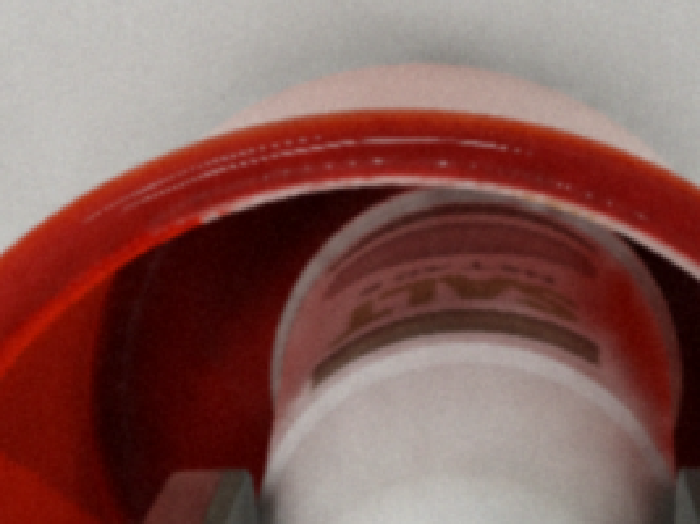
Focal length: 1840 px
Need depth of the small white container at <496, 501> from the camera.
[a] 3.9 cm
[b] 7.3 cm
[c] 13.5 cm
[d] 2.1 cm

c

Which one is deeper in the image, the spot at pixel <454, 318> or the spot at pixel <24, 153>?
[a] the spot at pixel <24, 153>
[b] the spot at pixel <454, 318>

a

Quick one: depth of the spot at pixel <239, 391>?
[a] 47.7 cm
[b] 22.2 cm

b

